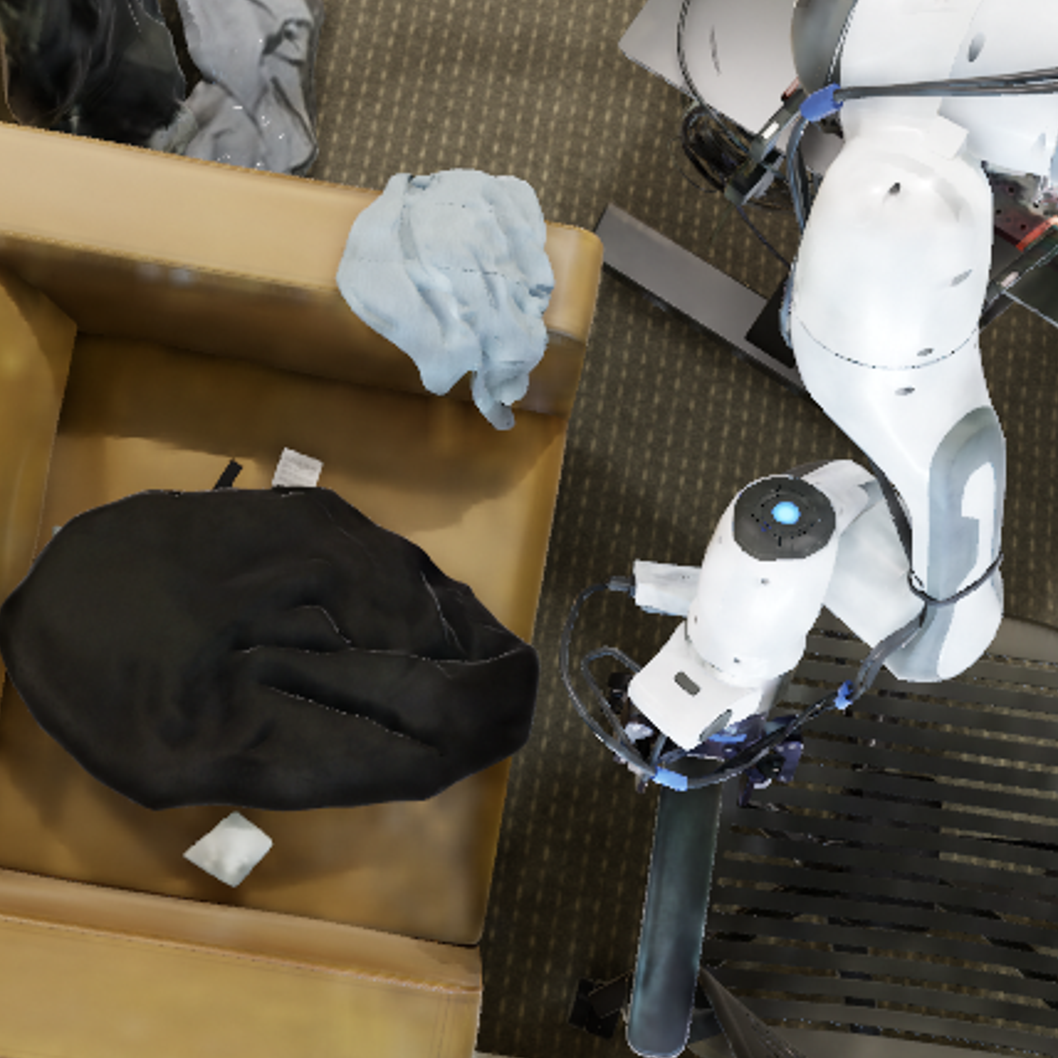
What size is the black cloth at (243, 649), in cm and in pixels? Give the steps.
Physical span ≈ 42.4 cm
Opposite edges: (81, 513), (421, 800)
Span in the image = sqrt((421 - 81)^2 + (800 - 513)^2) = 445 px
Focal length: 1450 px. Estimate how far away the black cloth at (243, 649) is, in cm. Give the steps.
Depth = focal length * physical span / span in the image = 1450 * 42.4 / 445 = 138.2 cm
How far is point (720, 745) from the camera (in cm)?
110.9
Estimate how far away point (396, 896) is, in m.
1.42
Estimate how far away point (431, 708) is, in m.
1.33
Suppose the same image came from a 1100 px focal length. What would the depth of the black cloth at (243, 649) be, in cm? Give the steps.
Depth = focal length * physical span / span in the image = 1100 * 42.4 / 445 = 104.8 cm
